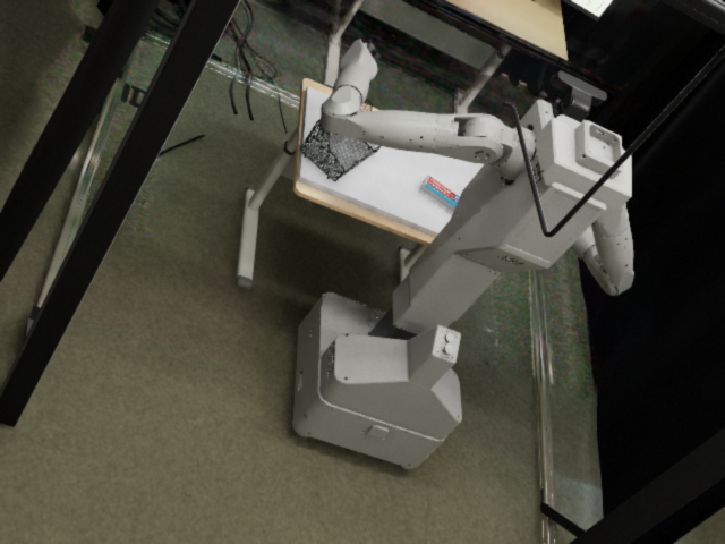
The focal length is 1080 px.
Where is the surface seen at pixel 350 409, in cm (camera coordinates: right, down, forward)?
(-3.9, 45.0, 353.9)

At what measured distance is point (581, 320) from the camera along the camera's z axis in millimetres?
4939

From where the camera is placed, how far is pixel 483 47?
5322 millimetres

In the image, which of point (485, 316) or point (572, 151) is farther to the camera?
point (485, 316)

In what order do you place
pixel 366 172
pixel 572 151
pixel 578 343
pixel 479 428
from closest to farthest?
1. pixel 572 151
2. pixel 366 172
3. pixel 479 428
4. pixel 578 343

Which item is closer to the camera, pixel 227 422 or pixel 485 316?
pixel 227 422

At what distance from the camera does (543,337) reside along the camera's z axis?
4621 millimetres

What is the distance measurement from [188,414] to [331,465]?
526 millimetres

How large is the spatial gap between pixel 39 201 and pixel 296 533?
136.7 cm

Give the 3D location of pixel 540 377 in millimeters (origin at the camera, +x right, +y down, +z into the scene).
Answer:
(732, 435, 4440)

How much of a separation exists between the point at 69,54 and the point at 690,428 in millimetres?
2770

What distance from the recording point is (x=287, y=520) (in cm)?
346.6

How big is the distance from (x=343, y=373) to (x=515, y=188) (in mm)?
838

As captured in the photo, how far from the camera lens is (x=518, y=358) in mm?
4544

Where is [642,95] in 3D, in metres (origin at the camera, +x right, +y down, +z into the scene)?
(1.225, -0.769, 4.724)

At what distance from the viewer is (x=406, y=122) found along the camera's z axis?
307.4cm

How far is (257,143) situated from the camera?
4.585 meters

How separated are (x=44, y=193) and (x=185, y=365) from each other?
107.4 cm

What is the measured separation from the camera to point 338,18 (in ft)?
18.125

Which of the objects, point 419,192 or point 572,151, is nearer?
point 572,151

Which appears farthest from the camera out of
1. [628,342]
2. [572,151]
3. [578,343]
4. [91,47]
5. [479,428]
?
[578,343]

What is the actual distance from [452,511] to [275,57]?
232.9 cm

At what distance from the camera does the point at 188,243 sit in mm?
4020
